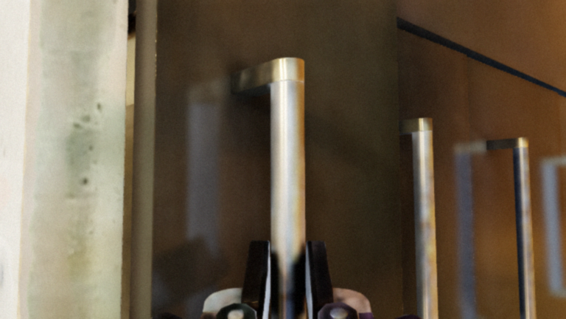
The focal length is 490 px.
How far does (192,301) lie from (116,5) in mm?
116

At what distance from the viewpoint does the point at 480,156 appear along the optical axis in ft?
1.411

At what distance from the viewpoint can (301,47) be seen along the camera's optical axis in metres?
0.231

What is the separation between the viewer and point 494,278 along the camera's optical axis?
1.419ft

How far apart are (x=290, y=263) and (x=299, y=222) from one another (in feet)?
0.048

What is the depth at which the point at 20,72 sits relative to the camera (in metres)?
0.170

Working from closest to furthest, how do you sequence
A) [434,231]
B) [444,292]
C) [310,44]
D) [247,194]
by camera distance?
1. [247,194]
2. [310,44]
3. [434,231]
4. [444,292]

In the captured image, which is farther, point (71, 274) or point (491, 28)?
point (491, 28)

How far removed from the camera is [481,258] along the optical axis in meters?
0.419

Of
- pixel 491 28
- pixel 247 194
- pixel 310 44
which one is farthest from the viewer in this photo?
pixel 491 28

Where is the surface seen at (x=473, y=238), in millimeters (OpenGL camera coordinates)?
(161, -67, -411)

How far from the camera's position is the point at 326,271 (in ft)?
0.532

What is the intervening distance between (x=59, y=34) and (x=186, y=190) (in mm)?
71

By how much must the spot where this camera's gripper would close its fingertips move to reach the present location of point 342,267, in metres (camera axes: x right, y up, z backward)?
(0.027, -0.016, -0.057)

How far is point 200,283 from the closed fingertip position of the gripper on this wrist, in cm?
3.5

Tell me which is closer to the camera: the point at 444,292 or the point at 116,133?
the point at 116,133

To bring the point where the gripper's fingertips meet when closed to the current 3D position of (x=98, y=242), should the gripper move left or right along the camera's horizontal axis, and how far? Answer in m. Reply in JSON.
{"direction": "left", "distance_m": 0.069}

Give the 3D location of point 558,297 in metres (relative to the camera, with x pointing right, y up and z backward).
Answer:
(0.303, -0.152, -0.535)

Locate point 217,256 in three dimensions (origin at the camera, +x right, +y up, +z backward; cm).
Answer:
(-2.6, -3.8, -19.1)

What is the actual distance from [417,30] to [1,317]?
1.066 feet

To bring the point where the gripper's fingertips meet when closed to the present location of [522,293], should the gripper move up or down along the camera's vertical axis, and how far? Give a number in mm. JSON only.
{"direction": "down", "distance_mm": 74}

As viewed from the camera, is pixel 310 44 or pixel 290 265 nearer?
pixel 290 265

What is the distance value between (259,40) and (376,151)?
0.307ft

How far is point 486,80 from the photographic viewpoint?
447 mm

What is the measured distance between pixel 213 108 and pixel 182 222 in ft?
0.152

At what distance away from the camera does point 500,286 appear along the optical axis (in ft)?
1.445

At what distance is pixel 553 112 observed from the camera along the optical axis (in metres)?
0.559
